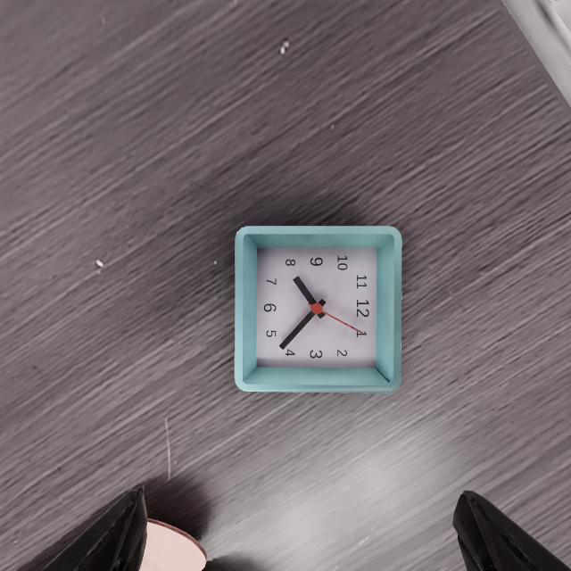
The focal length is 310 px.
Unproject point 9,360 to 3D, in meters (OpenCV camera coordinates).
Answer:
(-0.129, 0.035, 0.144)

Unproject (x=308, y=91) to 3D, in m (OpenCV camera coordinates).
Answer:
(0.010, -0.089, 0.141)

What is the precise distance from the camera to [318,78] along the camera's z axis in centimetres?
14.1

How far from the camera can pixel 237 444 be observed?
0.466ft

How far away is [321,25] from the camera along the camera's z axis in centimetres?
14.1

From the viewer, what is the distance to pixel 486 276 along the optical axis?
14.0cm

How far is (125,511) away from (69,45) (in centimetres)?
19.0

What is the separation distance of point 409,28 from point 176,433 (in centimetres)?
21.3

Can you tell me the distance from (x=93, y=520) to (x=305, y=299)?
144 millimetres

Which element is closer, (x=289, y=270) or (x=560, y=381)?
(x=289, y=270)

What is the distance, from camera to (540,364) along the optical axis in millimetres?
139

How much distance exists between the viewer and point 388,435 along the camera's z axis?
0.141m

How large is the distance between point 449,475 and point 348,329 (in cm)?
8.8

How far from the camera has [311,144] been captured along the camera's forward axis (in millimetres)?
141

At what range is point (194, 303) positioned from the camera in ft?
0.468

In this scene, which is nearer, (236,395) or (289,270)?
(289,270)
